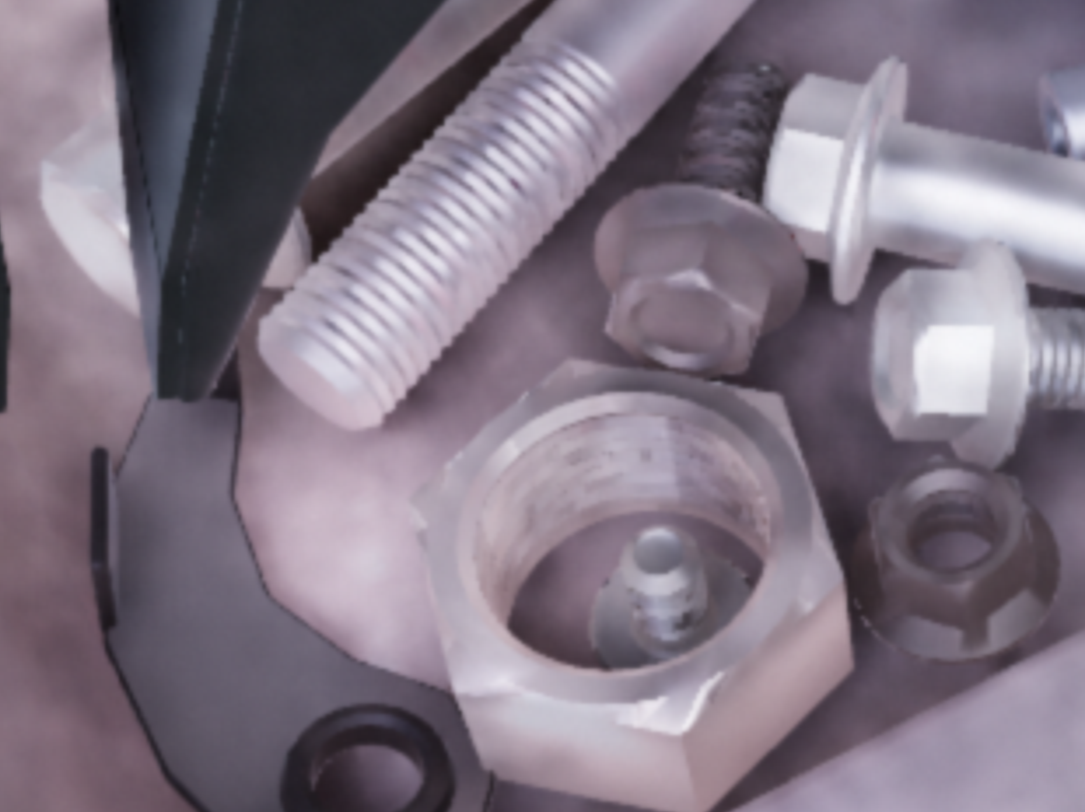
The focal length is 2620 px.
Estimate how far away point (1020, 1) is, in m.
0.20
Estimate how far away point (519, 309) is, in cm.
18.9
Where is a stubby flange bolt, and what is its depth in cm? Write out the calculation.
Pixel: (932, 344)
Edges: (980, 240), (1042, 409)
Size in pixels = √((1042 - 980)² + (409 - 240)²) = 180 px
Actual size ≈ 1.2 cm
Depth = focal length · actual size / size in pixels = 2620 · 1.2 / 180 = 17.5 cm
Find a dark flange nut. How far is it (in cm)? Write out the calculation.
Pixel: (953, 491)
Edges: (869, 626), (1032, 507)
Size in pixels = √((1032 - 869)² + (626 - 507)²) = 202 px
Actual size ≈ 1.4 cm
Depth = focal length · actual size / size in pixels = 2620 · 1.4 / 202 = 18.2 cm
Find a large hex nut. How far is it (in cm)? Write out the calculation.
Pixel: (603, 460)
Edges: (441, 637), (829, 540)
Size in pixels = √((829 - 441)² + (637 - 540)²) = 400 px
Actual size ≈ 2.4 cm
Depth = focal length · actual size / size in pixels = 2620 · 2.4 / 400 = 15.7 cm
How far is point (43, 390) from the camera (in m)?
0.18
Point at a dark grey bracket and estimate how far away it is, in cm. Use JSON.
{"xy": [204, 715], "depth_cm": 16.7}
